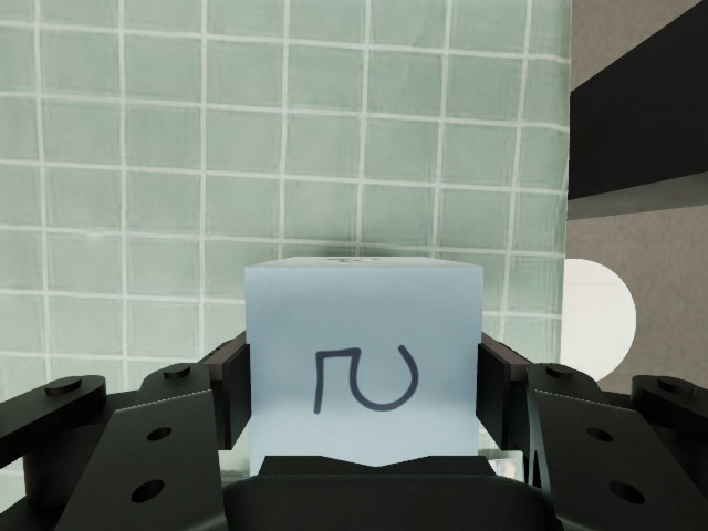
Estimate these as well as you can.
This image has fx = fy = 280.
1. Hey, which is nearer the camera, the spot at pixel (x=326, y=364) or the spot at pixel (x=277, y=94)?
The spot at pixel (x=326, y=364).
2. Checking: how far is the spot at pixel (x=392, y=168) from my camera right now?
16.7 centimeters.
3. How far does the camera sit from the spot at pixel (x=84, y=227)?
16.7 centimeters.
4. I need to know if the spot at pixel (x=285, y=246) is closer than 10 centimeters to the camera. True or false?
False.
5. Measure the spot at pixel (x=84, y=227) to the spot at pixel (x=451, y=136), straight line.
22.6 centimeters.
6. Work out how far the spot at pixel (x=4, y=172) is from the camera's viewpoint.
16.4 centimeters.
